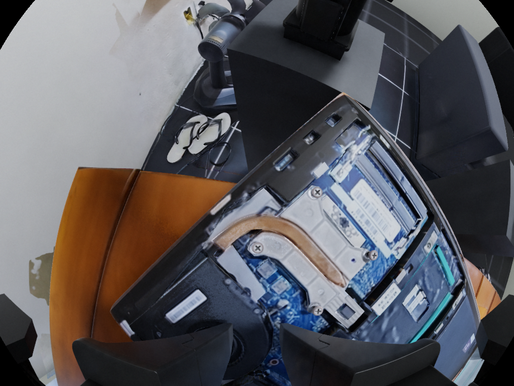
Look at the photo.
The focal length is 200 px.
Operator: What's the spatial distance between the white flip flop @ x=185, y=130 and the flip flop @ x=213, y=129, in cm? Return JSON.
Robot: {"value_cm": 14.8}
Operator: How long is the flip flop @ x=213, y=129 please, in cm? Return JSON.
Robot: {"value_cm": 23.4}
